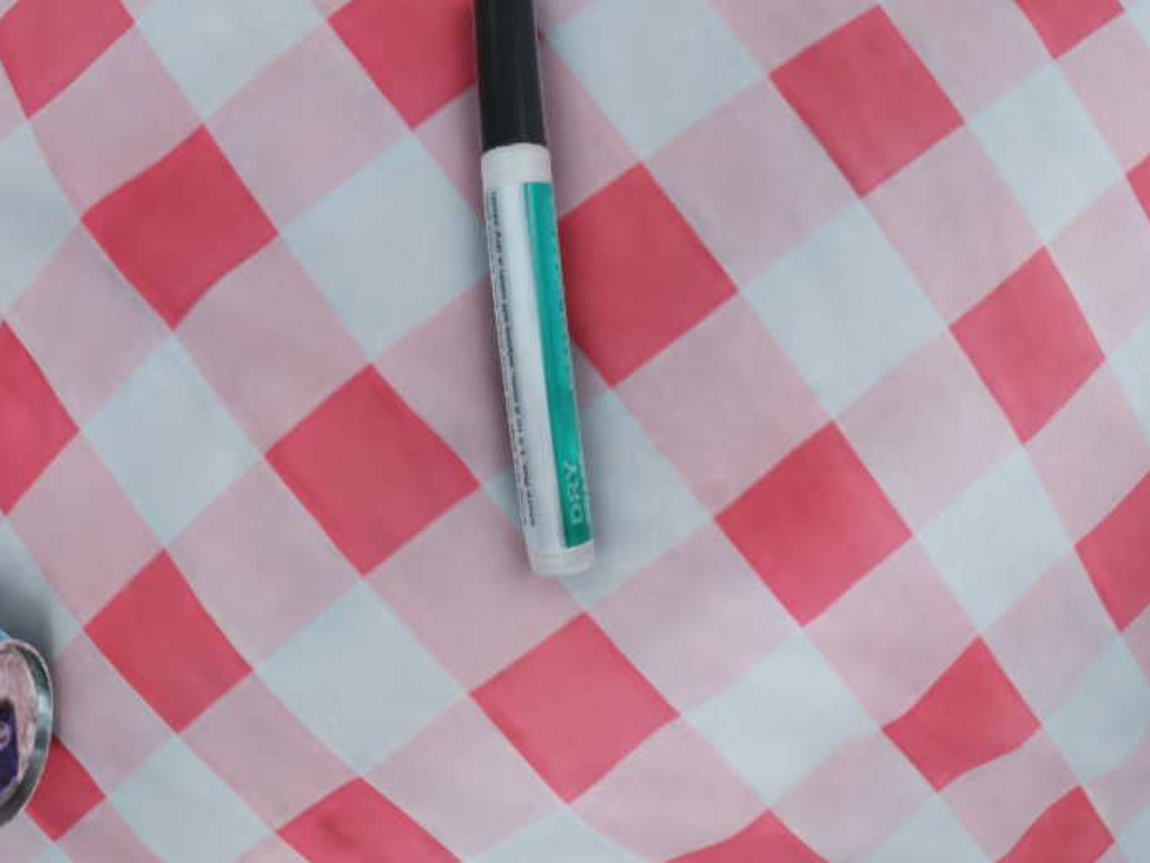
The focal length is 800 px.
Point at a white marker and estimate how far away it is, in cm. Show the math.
Pixel: (540, 319)
Edges: (512, 144), (561, 575)
Apparent size = √((561 − 512)² + (575 − 144)²) = 434 px
Physical size ≈ 9.9 cm
Depth = focal length × physical size ÷ apparent size = 800 × 9.9 ÷ 434 = 18.2 cm
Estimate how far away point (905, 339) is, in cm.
20.7
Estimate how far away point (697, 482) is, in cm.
20.1
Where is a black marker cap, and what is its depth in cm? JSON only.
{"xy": [525, 117], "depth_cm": 16.9}
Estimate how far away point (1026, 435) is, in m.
0.213
